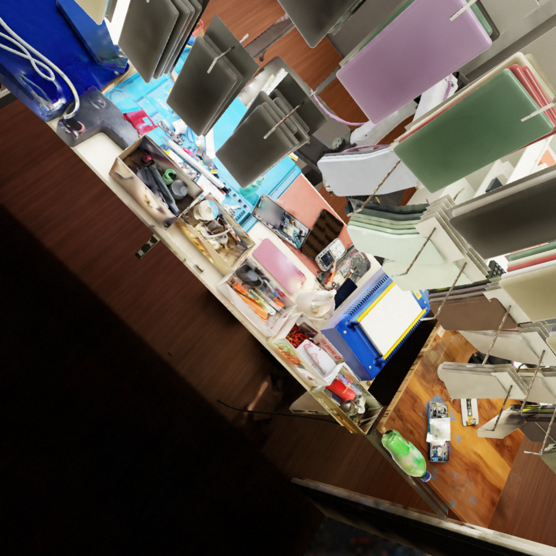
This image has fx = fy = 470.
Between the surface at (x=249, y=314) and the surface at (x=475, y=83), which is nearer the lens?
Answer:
surface at (x=475, y=83)
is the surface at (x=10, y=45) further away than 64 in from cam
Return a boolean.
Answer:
false
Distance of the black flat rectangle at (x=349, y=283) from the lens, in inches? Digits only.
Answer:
51
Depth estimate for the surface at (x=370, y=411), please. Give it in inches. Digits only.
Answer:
50
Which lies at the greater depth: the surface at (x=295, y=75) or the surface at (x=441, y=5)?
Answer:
surface at (x=295, y=75)
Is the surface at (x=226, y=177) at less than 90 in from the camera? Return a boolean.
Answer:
true
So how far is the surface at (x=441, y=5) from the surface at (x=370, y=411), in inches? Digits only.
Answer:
41
